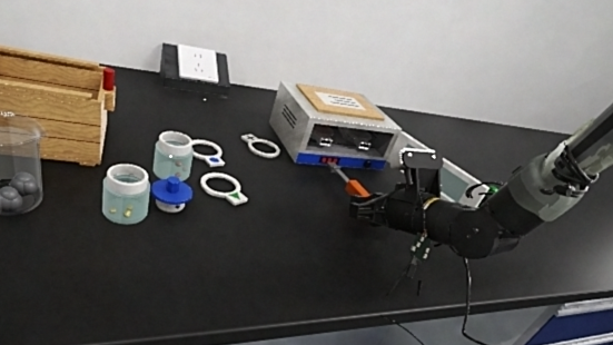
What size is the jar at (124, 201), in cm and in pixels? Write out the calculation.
True size ≈ 7.4 cm
Edge pixels: (123, 223), (128, 164)
Apparent size = √((128 − 123)² + (223 − 164)²) = 59 px
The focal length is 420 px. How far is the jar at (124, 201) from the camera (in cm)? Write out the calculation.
Distance = focal length × true size / apparent size = 420 × 7.4 / 59 = 52.7 cm
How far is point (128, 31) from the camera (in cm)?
89.2
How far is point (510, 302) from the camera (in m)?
0.62
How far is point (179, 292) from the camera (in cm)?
46.3
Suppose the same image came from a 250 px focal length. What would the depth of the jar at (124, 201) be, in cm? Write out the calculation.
Distance = focal length × true size / apparent size = 250 × 7.4 / 59 = 31.4 cm
